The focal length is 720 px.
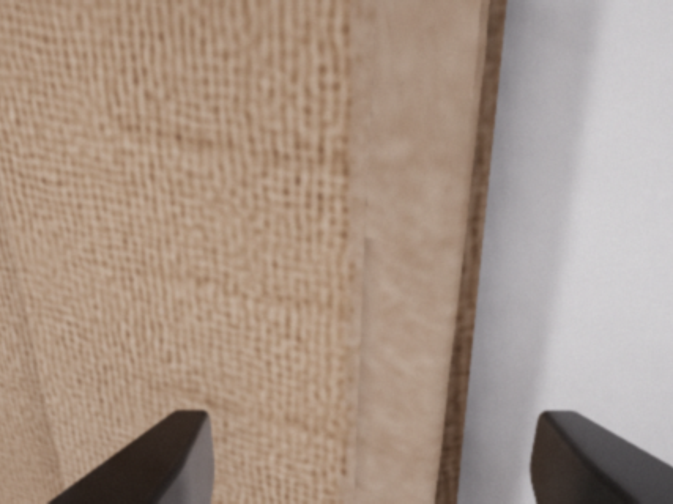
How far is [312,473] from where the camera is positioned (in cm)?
15.0

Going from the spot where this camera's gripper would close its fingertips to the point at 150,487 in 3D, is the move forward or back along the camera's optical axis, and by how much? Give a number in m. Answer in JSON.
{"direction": "back", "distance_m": 0.023}

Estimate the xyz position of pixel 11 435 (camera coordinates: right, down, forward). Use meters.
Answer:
(-0.095, 0.054, 0.210)

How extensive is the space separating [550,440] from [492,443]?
80 millimetres

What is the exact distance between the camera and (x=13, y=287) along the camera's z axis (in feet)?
0.600

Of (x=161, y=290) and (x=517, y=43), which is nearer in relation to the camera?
(x=517, y=43)

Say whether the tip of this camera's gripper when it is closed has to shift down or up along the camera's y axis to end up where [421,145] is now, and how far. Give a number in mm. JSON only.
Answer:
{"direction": "up", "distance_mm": 38}

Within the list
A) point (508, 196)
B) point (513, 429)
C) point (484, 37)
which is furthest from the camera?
point (513, 429)

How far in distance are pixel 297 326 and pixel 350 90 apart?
4.6cm

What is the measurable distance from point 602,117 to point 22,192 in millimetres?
114

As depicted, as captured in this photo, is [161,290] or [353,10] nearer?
[353,10]

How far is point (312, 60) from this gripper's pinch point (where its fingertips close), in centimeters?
5.9

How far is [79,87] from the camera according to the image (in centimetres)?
13.2

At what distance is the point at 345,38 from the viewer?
0.360 ft

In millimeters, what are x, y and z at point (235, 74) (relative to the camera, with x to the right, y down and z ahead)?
(-17, -29, 118)

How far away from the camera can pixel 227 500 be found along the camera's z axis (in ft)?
0.537

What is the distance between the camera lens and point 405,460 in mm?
140

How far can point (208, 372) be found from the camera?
0.489ft

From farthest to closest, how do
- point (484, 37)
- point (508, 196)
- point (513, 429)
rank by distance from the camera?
point (513, 429) > point (508, 196) > point (484, 37)

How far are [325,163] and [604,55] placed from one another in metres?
0.048

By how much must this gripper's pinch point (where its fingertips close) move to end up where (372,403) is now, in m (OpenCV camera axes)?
(0.002, 0.007, 0.050)

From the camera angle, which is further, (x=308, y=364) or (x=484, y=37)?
(x=308, y=364)

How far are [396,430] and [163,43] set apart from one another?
82mm

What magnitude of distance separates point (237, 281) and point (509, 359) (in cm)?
5.7

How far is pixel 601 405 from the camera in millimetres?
143

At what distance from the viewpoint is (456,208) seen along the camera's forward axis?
11.5 cm

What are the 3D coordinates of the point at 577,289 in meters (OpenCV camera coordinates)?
(0.045, 0.007, 0.135)
